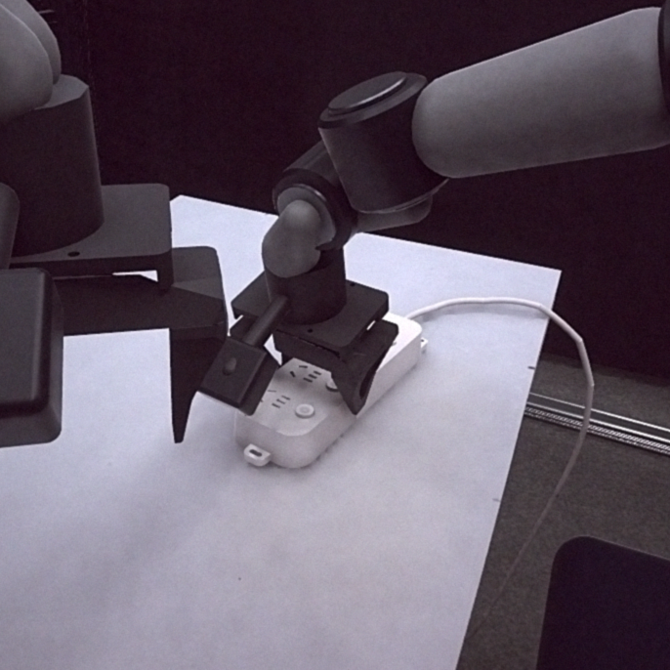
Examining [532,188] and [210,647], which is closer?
[210,647]

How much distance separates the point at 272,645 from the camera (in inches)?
16.60

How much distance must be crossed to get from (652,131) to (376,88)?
0.14 m

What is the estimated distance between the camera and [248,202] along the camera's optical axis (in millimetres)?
2020

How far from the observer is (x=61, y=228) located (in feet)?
0.78

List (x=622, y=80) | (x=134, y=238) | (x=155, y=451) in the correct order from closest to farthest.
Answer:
1. (x=134, y=238)
2. (x=622, y=80)
3. (x=155, y=451)

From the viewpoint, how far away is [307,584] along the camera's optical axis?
45.9 centimetres

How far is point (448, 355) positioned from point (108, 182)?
1811mm

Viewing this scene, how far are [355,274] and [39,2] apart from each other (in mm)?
1271

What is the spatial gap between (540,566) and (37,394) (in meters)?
1.32

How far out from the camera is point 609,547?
793 mm

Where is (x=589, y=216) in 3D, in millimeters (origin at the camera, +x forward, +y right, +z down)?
(1710, 589, -275)

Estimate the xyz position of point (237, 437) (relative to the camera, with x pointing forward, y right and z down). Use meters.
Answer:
(0.562, -0.074, 0.078)

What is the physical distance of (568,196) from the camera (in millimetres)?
1705

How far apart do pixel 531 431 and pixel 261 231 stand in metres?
1.01

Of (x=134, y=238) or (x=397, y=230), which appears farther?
(x=397, y=230)

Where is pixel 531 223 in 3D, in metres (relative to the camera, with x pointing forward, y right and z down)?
(1.762, 0.470, -0.267)

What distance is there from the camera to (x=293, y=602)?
0.45 meters

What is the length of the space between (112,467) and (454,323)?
0.36 m

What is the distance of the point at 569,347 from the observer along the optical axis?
1.88 m

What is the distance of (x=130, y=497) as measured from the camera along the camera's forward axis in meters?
0.51

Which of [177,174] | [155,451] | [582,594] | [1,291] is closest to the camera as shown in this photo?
[1,291]

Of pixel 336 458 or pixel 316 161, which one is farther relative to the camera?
pixel 336 458
